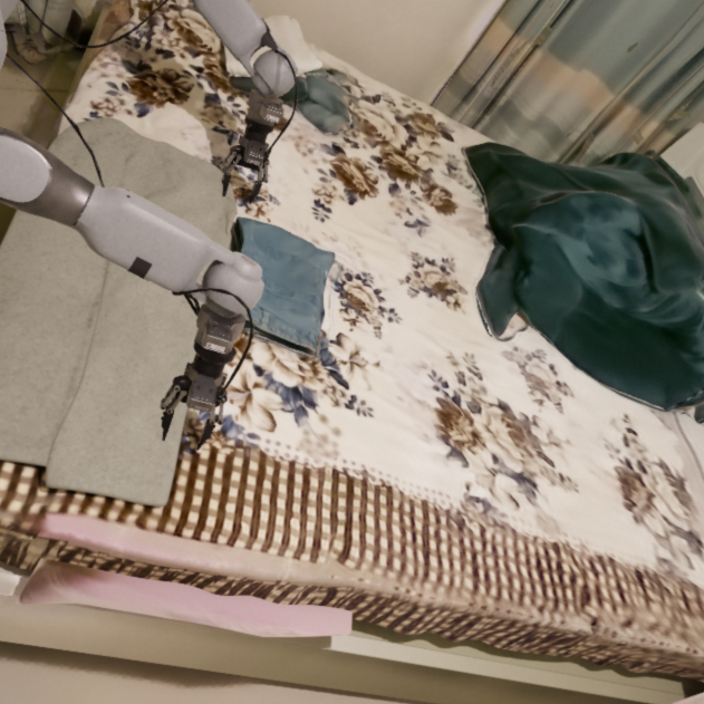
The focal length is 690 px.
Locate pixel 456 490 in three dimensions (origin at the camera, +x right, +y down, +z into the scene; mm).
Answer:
(228, 301, 1501)

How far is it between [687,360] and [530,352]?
0.538 meters

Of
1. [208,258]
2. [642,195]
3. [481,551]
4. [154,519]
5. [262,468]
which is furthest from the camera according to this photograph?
[642,195]

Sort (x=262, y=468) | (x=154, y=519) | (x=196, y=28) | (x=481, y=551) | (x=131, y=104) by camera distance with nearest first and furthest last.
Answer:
1. (x=154, y=519)
2. (x=262, y=468)
3. (x=481, y=551)
4. (x=131, y=104)
5. (x=196, y=28)

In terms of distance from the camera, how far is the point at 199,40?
6.587 feet

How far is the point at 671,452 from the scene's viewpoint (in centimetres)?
206.3

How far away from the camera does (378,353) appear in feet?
5.328

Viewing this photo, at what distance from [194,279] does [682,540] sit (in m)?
1.497

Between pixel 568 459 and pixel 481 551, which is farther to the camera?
pixel 568 459

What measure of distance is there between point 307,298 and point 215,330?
512 millimetres

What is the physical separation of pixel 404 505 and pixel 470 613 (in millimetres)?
249

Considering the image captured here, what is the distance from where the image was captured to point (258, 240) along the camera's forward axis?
61.48 inches

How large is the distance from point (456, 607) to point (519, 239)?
3.704ft

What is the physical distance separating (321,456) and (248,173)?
2.700 feet

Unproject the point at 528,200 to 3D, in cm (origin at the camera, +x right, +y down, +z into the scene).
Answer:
(55.6, -47.9, 217.9)

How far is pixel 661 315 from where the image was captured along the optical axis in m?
2.111

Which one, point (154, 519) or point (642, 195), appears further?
point (642, 195)

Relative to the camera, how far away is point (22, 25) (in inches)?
91.65

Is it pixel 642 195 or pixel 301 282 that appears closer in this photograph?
pixel 301 282

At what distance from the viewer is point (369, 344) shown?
1625 millimetres

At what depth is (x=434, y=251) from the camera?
2007mm

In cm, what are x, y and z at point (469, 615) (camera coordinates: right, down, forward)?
(23.5, 52.9, 138.4)

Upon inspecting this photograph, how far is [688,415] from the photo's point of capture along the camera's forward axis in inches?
86.45
